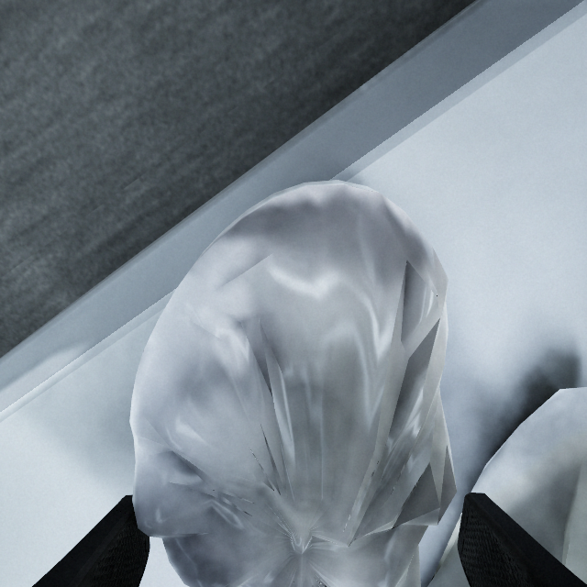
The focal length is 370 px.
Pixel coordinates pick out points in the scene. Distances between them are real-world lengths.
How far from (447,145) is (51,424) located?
0.162 m

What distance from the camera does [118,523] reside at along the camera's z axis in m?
0.094

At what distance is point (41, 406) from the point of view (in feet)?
0.435

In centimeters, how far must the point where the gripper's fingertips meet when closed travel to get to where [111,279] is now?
11.9

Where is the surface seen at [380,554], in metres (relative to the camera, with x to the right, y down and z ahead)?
(0.023, 0.068, 0.097)

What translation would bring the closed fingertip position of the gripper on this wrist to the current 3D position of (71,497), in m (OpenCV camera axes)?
(-0.093, 0.013, 0.039)

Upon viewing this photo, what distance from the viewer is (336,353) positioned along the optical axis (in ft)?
0.258

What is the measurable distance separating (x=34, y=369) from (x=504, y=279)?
173 mm

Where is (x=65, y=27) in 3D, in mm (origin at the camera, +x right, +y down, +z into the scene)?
(-340, -398, 552)

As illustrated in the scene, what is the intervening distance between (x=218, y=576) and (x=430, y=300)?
0.291 ft

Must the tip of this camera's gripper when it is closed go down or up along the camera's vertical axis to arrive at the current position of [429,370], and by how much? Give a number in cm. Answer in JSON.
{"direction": "up", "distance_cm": 5.3}

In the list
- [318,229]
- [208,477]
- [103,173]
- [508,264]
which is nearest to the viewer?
[318,229]

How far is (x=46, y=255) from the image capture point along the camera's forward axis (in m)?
0.683

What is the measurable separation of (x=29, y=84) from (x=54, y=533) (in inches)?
26.67

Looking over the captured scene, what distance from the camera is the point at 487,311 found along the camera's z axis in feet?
0.401

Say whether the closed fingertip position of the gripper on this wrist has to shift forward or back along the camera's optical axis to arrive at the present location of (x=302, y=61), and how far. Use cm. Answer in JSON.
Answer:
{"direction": "forward", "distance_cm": 46.6}

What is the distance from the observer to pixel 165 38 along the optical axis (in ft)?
1.839

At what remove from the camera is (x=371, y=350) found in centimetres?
7.4

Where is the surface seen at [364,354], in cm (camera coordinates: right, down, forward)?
(1.4, 1.2, 7.4)

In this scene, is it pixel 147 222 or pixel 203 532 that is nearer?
pixel 203 532

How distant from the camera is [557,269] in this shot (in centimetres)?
11.7

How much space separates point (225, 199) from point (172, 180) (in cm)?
55.4

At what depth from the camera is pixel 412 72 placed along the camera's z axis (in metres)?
0.119

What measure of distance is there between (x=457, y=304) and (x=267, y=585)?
0.100 m

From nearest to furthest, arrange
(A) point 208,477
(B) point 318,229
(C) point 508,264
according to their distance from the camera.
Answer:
(B) point 318,229 → (A) point 208,477 → (C) point 508,264

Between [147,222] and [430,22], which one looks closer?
[430,22]
